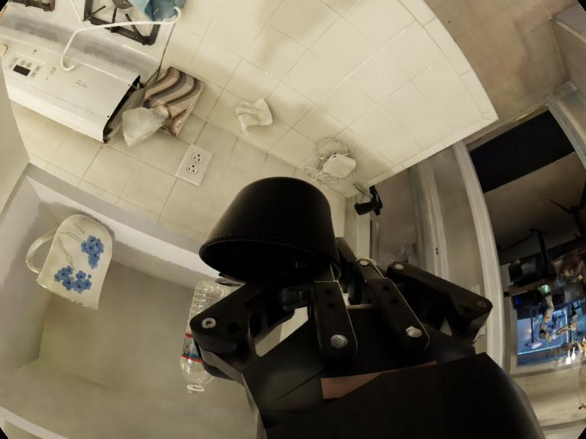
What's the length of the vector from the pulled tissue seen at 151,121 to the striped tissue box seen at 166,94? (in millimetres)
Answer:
The striped tissue box seen at 166,94 lies at a distance from the pulled tissue seen at 151,121 of about 73 mm.
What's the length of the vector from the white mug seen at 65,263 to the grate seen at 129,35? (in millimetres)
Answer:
The grate seen at 129,35 lies at a distance from the white mug seen at 65,263 of about 601 mm.
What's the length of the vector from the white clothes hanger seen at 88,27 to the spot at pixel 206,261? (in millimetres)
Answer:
The spot at pixel 206,261 lies at a distance from the white clothes hanger seen at 88,27 of about 612 mm.
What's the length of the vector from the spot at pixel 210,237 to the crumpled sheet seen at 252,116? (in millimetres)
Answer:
The crumpled sheet seen at 252,116 lies at a distance from the spot at pixel 210,237 of about 602 mm.
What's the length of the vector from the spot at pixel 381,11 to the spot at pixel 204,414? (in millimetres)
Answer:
The spot at pixel 204,414 lies at a distance from the spot at pixel 381,11 of about 877 mm.
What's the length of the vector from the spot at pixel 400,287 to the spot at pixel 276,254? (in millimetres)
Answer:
The spot at pixel 276,254 lies at a distance from the spot at pixel 400,287 of about 110 mm.
